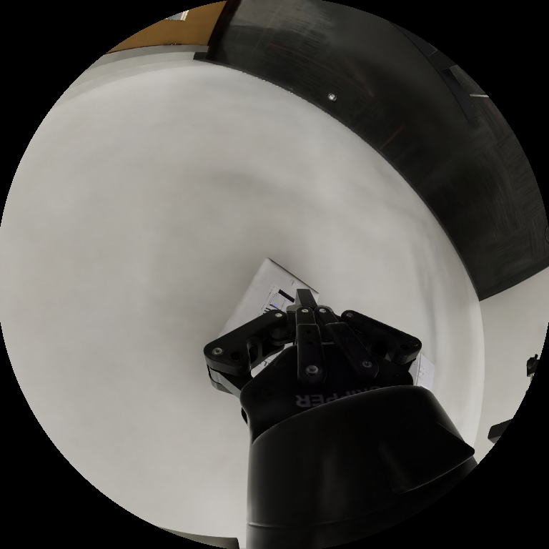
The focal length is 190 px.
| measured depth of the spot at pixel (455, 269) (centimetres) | 65.1 |
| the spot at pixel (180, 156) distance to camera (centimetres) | 21.8 |
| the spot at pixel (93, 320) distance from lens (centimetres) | 11.3 |
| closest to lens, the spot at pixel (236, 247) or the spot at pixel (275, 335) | spot at pixel (275, 335) |
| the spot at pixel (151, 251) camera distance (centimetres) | 16.0 |
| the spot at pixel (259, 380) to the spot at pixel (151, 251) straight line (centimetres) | 15.8 |
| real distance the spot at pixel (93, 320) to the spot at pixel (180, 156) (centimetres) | 23.8 |
